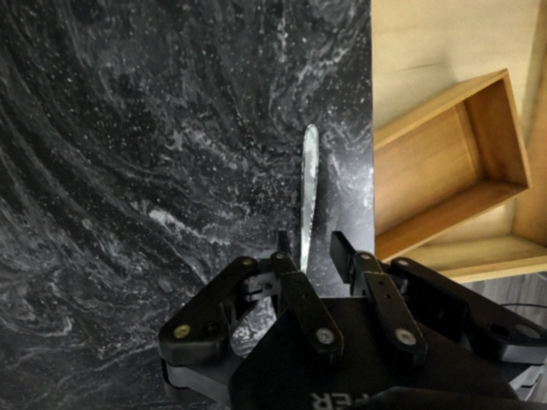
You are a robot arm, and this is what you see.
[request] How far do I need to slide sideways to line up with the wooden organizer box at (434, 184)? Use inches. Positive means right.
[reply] 8.4
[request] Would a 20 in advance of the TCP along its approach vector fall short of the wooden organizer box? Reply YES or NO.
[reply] NO
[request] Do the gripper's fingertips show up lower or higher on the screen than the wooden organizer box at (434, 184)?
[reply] lower
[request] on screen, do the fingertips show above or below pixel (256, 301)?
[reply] above
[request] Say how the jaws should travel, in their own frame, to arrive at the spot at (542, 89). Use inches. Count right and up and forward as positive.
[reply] 13.2, 5.6, 6.3
